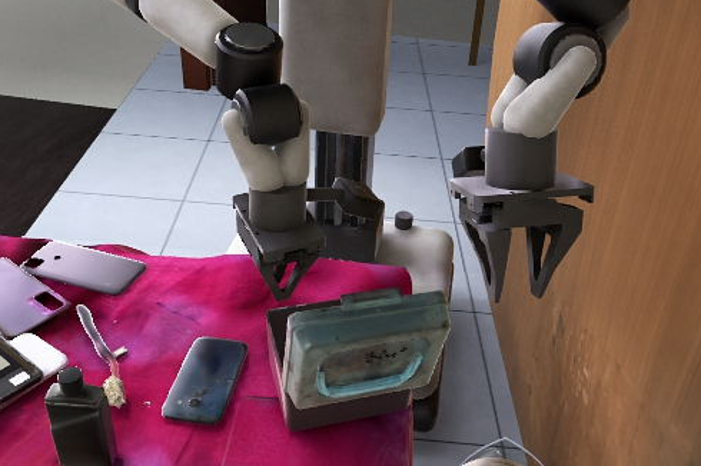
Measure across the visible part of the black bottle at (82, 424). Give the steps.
Physical size ≈ 5.6 cm
Endpoints: (50, 431), (111, 418)
Size in pixels = √((111 - 50)² + (431 - 418)²) = 62 px
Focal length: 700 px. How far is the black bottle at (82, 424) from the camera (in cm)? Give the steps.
Depth = focal length × physical size / size in pixels = 700 × 5.6 / 62 = 63.2 cm
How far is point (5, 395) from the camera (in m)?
0.731
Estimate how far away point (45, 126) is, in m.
2.423
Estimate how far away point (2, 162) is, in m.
2.196
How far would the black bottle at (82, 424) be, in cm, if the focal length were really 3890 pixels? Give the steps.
Depth = focal length × physical size / size in pixels = 3890 × 5.6 / 62 = 351.4 cm
